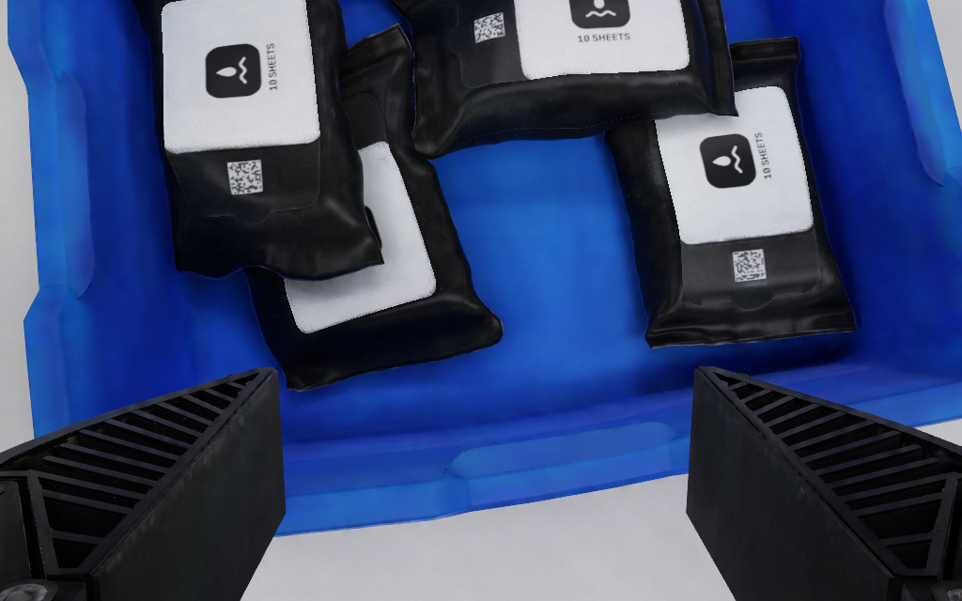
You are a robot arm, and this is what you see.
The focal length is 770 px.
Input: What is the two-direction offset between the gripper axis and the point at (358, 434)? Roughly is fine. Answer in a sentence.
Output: Centering the claw on the point at (358, 434) means moving it 5 cm left and 7 cm down.
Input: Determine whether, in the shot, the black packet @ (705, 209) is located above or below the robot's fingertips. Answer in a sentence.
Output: In the shot, the black packet @ (705, 209) is above the robot's fingertips.
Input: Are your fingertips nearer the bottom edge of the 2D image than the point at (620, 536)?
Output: No.
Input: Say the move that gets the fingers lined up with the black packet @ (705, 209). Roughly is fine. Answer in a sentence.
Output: For the TCP to aim directly at the black packet @ (705, 209), the required in-plane correction is 9 cm right and 2 cm up.
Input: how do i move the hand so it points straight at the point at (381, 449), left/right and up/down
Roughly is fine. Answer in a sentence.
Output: Lining up the fingers on the point at (381, 449) means moving them 4 cm left and 6 cm down.
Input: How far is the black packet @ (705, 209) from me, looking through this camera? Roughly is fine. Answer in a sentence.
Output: In camera coordinates, the black packet @ (705, 209) has a depth of 30 cm.
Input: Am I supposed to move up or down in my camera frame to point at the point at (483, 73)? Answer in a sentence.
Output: For pointing at the point at (483, 73), the required shift in the wrist image is up.
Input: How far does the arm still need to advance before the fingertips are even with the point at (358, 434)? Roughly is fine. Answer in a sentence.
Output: The approach-axis offset between the TCP and the point at (358, 434) is 16 cm.
